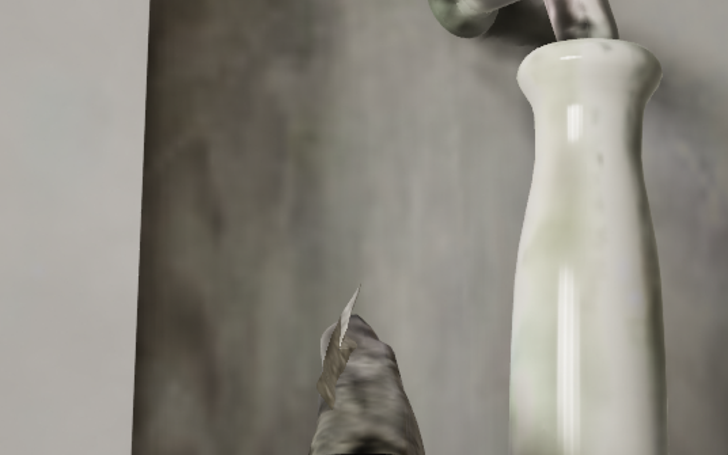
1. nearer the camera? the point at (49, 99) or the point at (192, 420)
the point at (49, 99)
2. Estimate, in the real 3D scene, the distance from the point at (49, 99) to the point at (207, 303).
0.041 meters
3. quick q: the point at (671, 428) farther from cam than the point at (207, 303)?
yes
